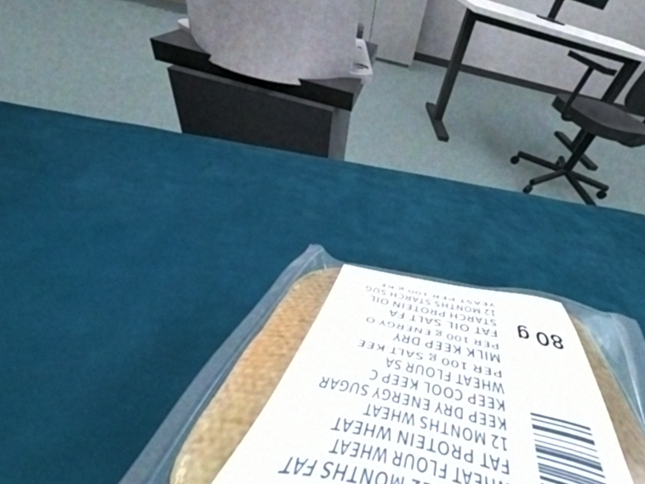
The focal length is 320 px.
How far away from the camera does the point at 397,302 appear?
83 millimetres

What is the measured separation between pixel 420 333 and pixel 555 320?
0.043 meters

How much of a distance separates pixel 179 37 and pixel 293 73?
0.354 ft

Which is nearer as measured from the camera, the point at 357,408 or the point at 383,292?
the point at 357,408

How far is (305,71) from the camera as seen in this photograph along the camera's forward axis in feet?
0.931

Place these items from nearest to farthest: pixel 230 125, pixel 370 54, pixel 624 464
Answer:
1. pixel 624 464
2. pixel 230 125
3. pixel 370 54

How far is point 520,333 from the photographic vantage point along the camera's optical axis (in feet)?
0.242

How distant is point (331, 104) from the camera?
290 millimetres

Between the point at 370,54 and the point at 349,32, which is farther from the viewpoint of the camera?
the point at 370,54

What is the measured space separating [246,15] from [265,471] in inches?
11.81

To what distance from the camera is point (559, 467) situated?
0.050m

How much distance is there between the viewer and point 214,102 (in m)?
0.312

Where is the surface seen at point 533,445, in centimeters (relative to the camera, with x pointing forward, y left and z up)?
(5.3, -4.2, -4.0)

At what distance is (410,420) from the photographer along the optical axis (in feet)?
0.193

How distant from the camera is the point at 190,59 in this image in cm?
30.2

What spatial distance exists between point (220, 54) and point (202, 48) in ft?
0.079

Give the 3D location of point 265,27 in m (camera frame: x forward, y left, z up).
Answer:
(0.265, 0.037, 0.167)

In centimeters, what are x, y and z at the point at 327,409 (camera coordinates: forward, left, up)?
(6.2, -0.2, -3.2)

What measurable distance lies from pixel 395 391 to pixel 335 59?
30.0 centimetres

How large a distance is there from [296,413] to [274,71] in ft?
0.922

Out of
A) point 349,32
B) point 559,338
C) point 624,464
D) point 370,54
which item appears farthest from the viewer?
point 370,54

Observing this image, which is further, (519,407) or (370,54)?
(370,54)

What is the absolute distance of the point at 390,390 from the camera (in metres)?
0.064
